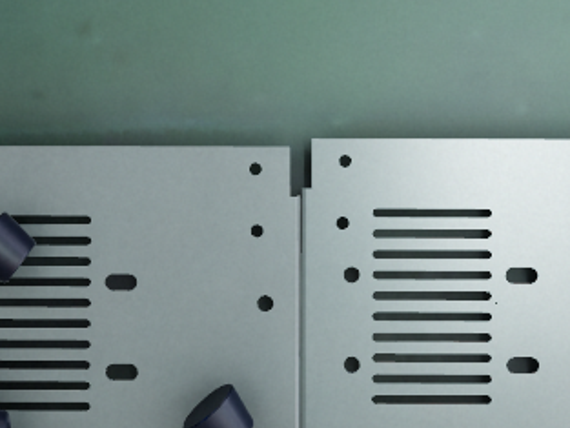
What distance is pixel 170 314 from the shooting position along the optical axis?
0.339m

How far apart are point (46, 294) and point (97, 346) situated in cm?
2.1

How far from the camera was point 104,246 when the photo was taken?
13.33 inches

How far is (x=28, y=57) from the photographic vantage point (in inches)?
13.64

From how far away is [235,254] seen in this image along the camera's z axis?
337 millimetres

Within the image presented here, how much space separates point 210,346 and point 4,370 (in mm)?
60

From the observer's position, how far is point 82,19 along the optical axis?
1.133 ft

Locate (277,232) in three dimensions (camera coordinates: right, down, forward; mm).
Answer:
(-2, 5, 337)

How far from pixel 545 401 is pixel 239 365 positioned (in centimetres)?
8.9

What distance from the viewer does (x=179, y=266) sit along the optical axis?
33.8cm

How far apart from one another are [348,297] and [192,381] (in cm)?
5.1

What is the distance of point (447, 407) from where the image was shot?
33.7cm

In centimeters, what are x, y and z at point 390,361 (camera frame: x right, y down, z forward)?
(3.2, 4.4, 34.7)

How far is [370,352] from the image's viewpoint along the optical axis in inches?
13.27

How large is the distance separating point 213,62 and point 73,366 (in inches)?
3.93

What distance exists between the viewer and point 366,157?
335mm

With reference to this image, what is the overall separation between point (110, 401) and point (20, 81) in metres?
0.098

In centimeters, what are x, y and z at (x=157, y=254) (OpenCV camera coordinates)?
(-3.7, 1.2, 33.8)
